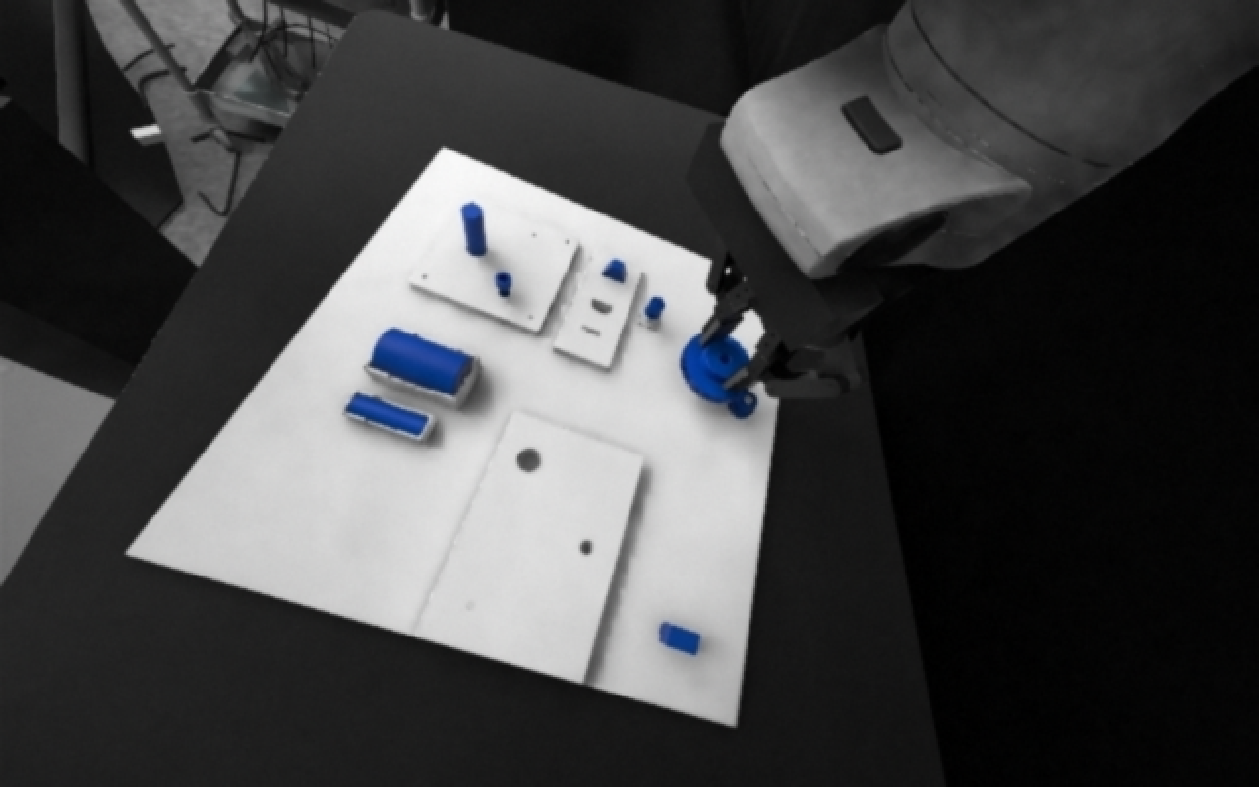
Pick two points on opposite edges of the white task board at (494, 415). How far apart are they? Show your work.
Actual size: about 38.0 cm
Endpoints: (430, 641), (557, 195)
Size in pixels = sqrt((557 - 430)^2 + (641 - 195)^2) = 464 px
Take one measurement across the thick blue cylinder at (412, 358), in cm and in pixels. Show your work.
Actual size: about 6.1 cm
Endpoints: (376, 345), (463, 378)
Size in pixels = sqrt((463 - 376)^2 + (378 - 345)^2) = 93 px
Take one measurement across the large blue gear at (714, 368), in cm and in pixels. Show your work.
Actual size: about 4.8 cm
Endpoints: (710, 399), (718, 340)
Size in pixels = sqrt((718 - 710)^2 + (399 - 340)^2) = 60 px
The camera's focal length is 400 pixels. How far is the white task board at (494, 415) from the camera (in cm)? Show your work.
Depth = focal length * actual size / size in pixels = 400 * 38.0 / 464 = 32.8 cm
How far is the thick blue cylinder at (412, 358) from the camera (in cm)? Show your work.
Depth = focal length * actual size / size in pixels = 400 * 6.1 / 93 = 26.2 cm
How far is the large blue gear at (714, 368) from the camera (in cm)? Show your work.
Depth = focal length * actual size / size in pixels = 400 * 4.8 / 60 = 32.0 cm
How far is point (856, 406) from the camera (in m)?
0.41
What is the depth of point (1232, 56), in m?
0.09
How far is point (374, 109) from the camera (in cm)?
39.5
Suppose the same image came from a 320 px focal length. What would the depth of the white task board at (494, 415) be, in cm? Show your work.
Depth = focal length * actual size / size in pixels = 320 * 38.0 / 464 = 26.2 cm
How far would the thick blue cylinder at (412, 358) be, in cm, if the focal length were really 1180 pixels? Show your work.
Depth = focal length * actual size / size in pixels = 1180 * 6.1 / 93 = 77.4 cm
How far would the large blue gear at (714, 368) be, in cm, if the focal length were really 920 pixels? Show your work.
Depth = focal length * actual size / size in pixels = 920 * 4.8 / 60 = 73.6 cm
